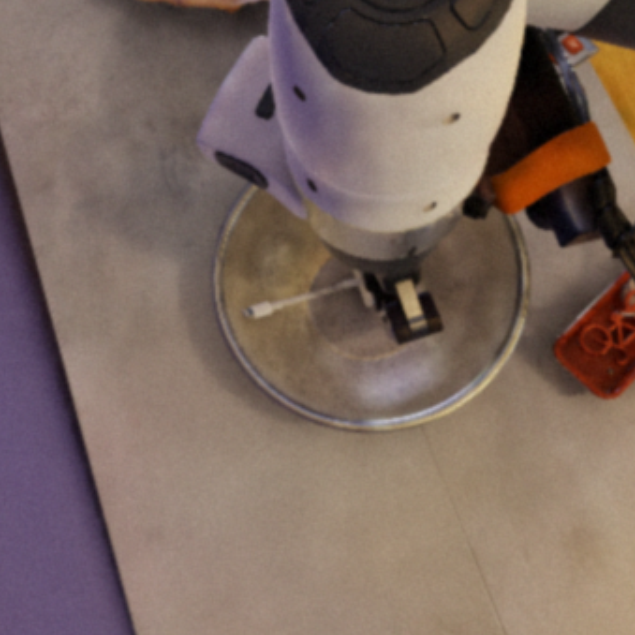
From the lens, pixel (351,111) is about 25.9 centimeters away.
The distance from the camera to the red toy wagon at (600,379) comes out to 56.5 centimeters.
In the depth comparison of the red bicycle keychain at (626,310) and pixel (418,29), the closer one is pixel (418,29).
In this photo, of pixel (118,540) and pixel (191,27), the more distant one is pixel (191,27).
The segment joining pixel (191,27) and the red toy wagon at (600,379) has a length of 40.7 centimeters.
